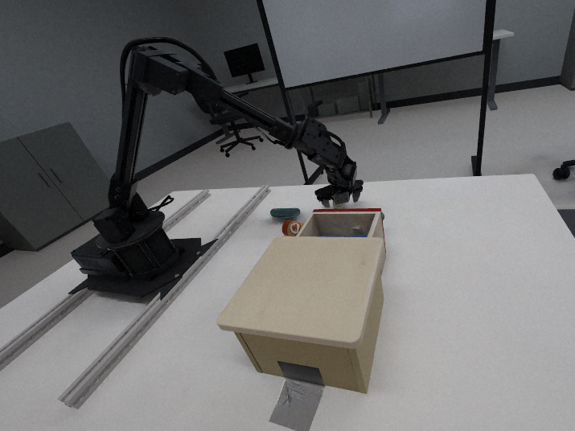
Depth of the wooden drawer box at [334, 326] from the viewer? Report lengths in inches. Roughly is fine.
10 inches
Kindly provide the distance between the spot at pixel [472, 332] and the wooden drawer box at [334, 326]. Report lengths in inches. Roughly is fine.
7 inches
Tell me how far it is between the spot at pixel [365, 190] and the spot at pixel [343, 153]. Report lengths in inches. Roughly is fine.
9 inches
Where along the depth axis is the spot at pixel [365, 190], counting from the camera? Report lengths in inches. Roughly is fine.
27 inches
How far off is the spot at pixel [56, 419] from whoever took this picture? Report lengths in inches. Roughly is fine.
15 inches
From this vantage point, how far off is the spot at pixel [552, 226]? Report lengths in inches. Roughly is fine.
16 inches
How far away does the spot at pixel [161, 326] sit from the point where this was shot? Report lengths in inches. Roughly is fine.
19 inches
